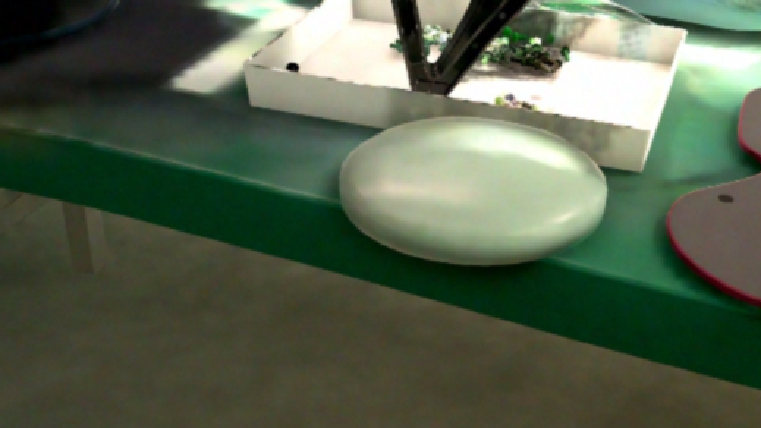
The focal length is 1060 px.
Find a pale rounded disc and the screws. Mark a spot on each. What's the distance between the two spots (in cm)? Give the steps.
Pale rounded disc: pixel (483, 200), depth ≈ 34.2 cm
Screws: pixel (540, 57), depth ≈ 47.3 cm
Difference across the image ≈ 7.7 cm
Depth difference = 47.3 - 34.2 = 13.1 cm
Total distance = √(difference across the image² + depth difference²) = √(7.7² + 13.1²) = 15.2 cm
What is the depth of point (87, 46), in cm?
47.9
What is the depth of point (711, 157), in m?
0.41
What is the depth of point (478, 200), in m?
0.34
